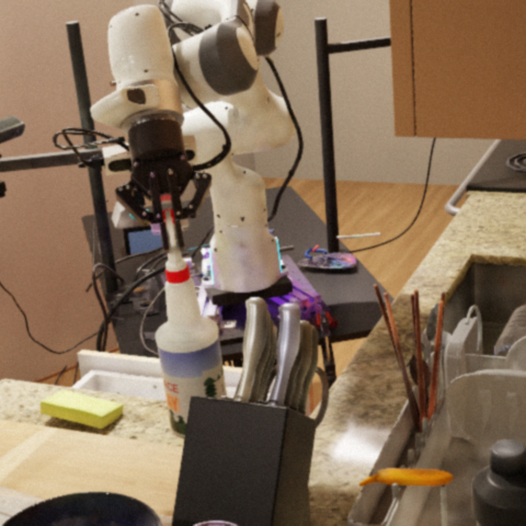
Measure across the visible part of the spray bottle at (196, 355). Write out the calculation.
Actual span ≈ 8.5 cm
Endpoints: (160, 362), (221, 352)
Span in pixels = sqrt((221 - 160)^2 + (362 - 352)^2) = 62 px
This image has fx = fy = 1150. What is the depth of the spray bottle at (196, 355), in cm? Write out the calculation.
Depth = focal length * actual span / span in pixels = 1150 * 8.5 / 62 = 157.7 cm
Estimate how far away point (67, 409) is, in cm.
181.7
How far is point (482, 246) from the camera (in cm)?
238.2
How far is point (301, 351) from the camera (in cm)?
141.5
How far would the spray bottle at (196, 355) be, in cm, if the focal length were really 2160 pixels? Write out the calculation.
Depth = focal length * actual span / span in pixels = 2160 * 8.5 / 62 = 296.1 cm
